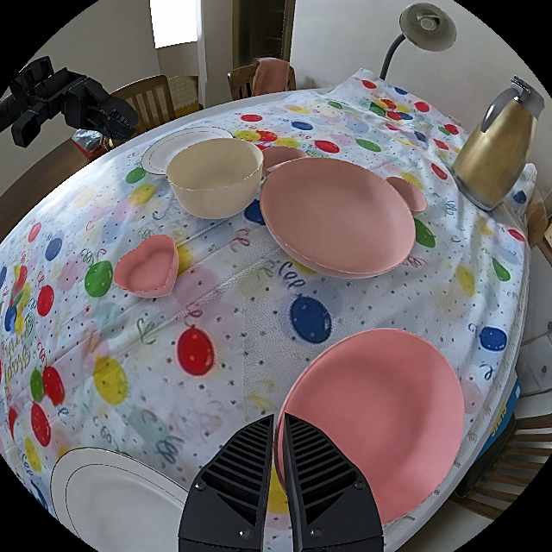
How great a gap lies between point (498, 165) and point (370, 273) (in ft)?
1.23

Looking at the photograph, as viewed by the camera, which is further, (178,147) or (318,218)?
(178,147)

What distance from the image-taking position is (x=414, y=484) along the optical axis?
0.07 m

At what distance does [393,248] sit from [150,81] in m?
1.37

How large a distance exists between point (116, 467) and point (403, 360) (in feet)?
0.76

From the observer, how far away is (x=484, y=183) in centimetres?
27.0

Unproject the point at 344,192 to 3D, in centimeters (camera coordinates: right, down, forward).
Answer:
(9.1, -11.0, 27.6)

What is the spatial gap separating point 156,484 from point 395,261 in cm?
28.9

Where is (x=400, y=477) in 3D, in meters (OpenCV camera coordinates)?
(0.078, 0.125, 0.085)

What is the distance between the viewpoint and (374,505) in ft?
0.12

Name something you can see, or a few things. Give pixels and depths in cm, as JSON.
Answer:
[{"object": "gold thermos jug", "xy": [498, 156], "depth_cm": 21.6}, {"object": "chair", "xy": [146, 84], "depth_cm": 74.4}, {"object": "pink heart dish", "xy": [156, 264], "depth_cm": 21.2}, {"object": "gooseneck lamp", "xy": [385, 65], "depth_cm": 42.1}, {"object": "cream bowl", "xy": [193, 176], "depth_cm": 25.9}, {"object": "pink bear shaped plate", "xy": [361, 220], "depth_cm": 25.3}]

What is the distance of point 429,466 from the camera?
0.08 meters

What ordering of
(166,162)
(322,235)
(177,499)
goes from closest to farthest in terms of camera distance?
(177,499) < (322,235) < (166,162)

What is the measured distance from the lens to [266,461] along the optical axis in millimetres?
60

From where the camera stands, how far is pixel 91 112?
0.735 ft

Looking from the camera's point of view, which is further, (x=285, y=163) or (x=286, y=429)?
(x=285, y=163)

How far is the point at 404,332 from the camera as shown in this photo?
103 mm

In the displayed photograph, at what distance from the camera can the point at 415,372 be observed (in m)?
0.12
